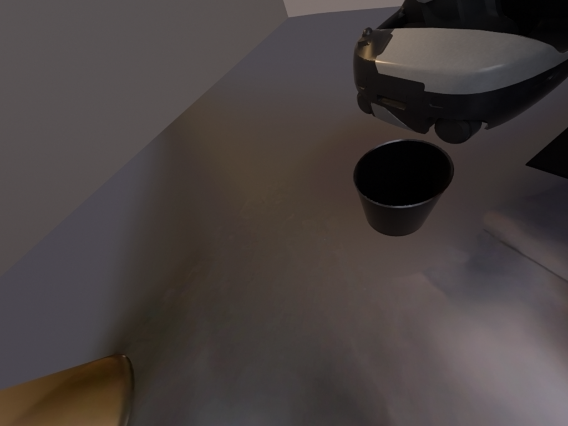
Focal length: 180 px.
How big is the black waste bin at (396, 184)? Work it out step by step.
Real span ~ 26.9 cm
Edges: (361, 157), (434, 206)
Span in pixels = sqrt((434 - 361)**2 + (206 - 157)**2) = 88 px
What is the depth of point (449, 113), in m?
0.669
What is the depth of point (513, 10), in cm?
66.7
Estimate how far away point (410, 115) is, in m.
0.778
